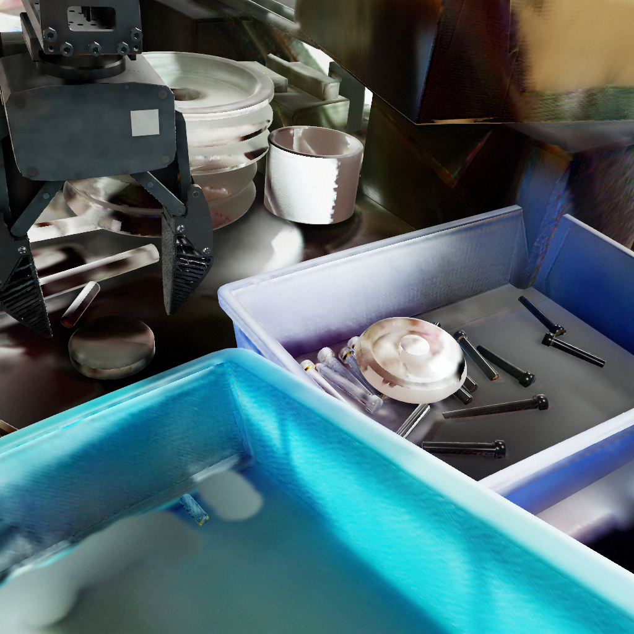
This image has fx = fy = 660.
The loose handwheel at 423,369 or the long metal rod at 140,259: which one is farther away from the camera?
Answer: The long metal rod is the farther one.
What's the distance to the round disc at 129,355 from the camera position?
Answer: It's about 43.0 cm away.
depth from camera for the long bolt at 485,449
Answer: Looks like 39.1 cm.
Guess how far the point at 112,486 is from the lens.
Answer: 31.3 cm or so.
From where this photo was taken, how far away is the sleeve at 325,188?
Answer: Estimated at 58.1 cm.
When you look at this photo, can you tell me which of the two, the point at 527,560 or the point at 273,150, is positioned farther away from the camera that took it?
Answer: It would be the point at 273,150.
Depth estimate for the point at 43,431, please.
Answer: Depth: 29.2 cm.
